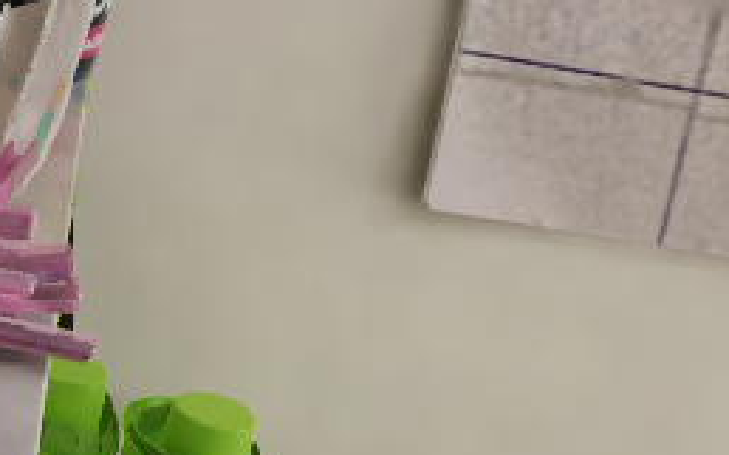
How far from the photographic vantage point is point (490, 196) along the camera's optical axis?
1.448m

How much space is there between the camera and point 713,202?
57.22 inches

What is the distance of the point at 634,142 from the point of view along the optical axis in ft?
4.730

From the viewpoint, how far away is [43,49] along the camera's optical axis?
1054 mm

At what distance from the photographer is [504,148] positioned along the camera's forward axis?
4.725 ft

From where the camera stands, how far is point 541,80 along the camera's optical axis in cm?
142.9

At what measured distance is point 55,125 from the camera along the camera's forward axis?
1089mm

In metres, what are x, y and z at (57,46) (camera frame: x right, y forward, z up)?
(-0.105, 1.059, 0.062)

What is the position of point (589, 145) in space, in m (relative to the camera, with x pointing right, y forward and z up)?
(0.104, 1.441, 0.038)

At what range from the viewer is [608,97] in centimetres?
143.4

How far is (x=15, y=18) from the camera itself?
106.3cm

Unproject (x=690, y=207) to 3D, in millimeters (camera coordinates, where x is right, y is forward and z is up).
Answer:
(153, 1454, 9)
